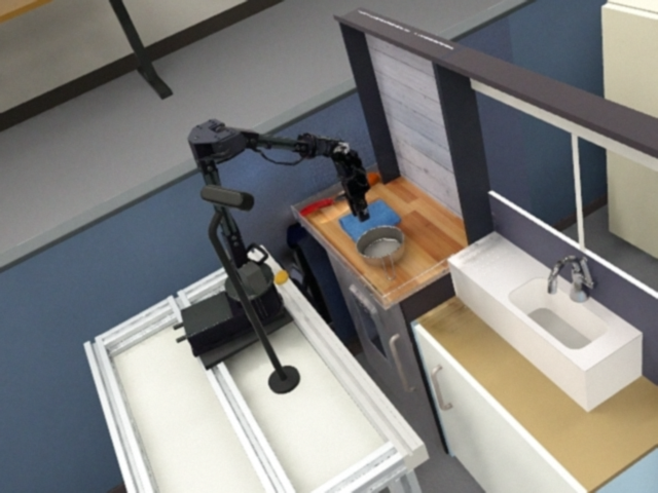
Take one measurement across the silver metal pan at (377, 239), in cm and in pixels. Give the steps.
Actual span ~ 10.1 cm
Opposite edges: (356, 241), (401, 256)
Span in pixels = sqrt((401 - 356)**2 + (256 - 241)**2) = 47 px
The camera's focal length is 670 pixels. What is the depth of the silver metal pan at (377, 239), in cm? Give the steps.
Depth = focal length * actual span / span in pixels = 670 * 10.1 / 47 = 144.0 cm
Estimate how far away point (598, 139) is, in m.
0.890
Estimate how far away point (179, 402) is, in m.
1.272
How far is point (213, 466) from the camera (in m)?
1.134
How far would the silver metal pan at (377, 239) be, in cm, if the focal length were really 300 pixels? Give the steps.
Depth = focal length * actual span / span in pixels = 300 * 10.1 / 47 = 64.5 cm
